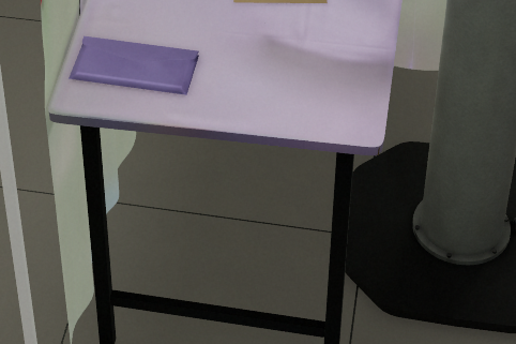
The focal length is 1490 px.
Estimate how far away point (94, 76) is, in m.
2.706
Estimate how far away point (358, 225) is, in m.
3.339
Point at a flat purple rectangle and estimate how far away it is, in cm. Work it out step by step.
Position in the image: (131, 63)
Edges: (77, 57), (193, 73)
Apparent span = √((193 - 77)² + (73 - 57)²) = 117 px
Actual span ≈ 21.8 cm
Depth = focal length × actual span / apparent span = 1490 × 21.8 / 117 = 277.6 cm
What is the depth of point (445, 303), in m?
3.160
